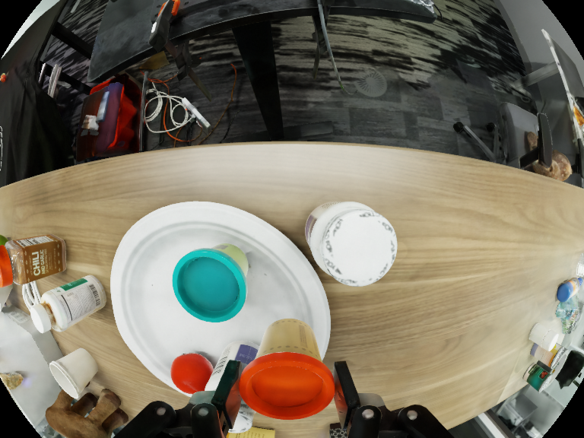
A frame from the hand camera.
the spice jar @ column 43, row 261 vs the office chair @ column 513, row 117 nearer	the spice jar
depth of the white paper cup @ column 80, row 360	178 millimeters
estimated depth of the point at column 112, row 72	237 millimeters
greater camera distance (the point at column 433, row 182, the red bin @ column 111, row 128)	the red bin @ column 111, row 128
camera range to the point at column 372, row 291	194 millimeters
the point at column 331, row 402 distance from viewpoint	205 millimeters
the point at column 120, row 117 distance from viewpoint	889 millimeters
